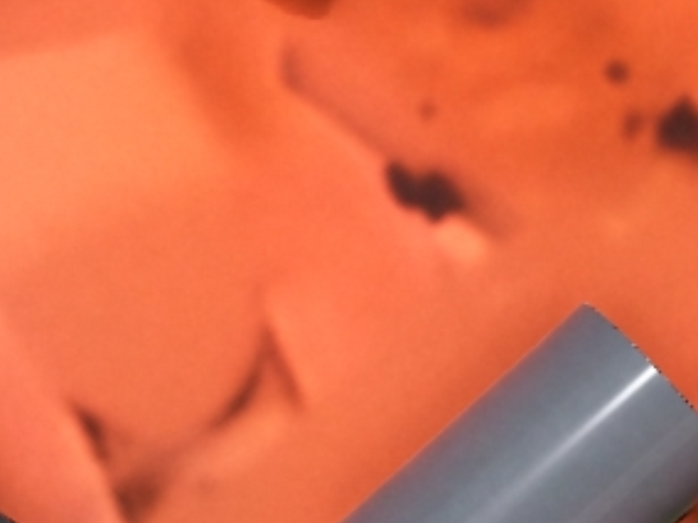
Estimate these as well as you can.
* **dist the surface at x=605, y=386 to the surface at x=492, y=497:** 2.1 cm.
* **the surface at x=305, y=487 observed depth:** 25.9 cm.
* **the surface at x=239, y=507 observed depth:** 25.9 cm.
* **camera depth of the surface at x=261, y=28:** 25.7 cm.
